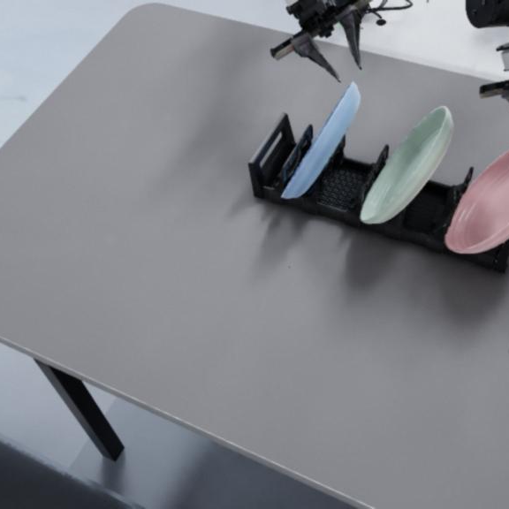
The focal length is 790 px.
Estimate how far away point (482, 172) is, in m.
1.162
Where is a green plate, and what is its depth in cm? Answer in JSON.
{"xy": [383, 196], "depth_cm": 118.9}
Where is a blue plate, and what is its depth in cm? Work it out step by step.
Location: (338, 123)
Endpoints: (291, 197), (358, 91)
Size in pixels = √((358 - 291)² + (197 - 91)²) = 125 px
True size ≈ 17.7 cm
Distance = focal length × true size / size in pixels = 790 × 17.7 / 125 = 111.9 cm
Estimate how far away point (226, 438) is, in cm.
100.4
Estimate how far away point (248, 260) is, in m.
1.171
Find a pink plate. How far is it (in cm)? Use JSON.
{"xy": [494, 210], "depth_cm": 110.5}
